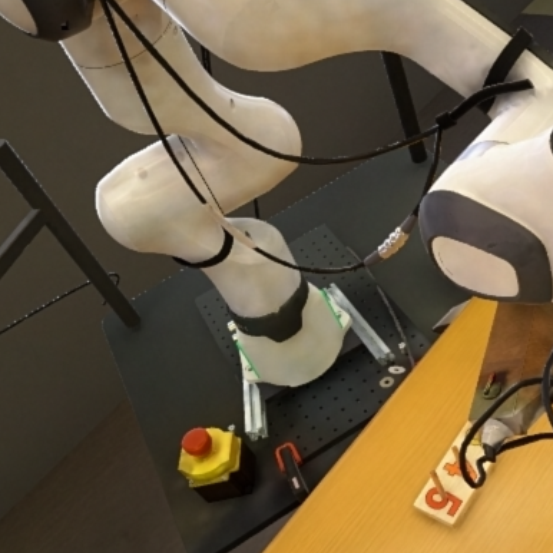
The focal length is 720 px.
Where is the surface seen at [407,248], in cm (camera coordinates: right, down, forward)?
(23.1, -4.8, 125.0)

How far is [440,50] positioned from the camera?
531 millimetres

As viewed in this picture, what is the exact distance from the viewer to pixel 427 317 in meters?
1.115

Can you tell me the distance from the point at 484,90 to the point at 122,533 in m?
2.021

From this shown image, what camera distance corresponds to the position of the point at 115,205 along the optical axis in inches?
33.70

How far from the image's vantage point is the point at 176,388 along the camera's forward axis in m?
1.216

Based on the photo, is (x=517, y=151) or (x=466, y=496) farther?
(x=466, y=496)

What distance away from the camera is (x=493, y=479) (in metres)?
0.769

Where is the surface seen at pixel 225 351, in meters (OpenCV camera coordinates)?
(-0.083, 0.128, 1.219)

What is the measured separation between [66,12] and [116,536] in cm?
193.4

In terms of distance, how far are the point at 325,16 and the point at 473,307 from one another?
57.2 cm

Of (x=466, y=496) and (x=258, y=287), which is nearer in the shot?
(x=466, y=496)

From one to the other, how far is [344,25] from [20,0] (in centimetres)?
24.0

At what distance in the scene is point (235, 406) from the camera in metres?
1.136

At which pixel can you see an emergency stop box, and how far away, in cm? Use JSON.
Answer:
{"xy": [232, 462], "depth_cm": 97.7}

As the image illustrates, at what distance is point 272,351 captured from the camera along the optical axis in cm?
103.0

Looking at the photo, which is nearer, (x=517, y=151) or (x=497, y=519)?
(x=517, y=151)

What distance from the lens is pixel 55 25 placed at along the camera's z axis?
589 millimetres
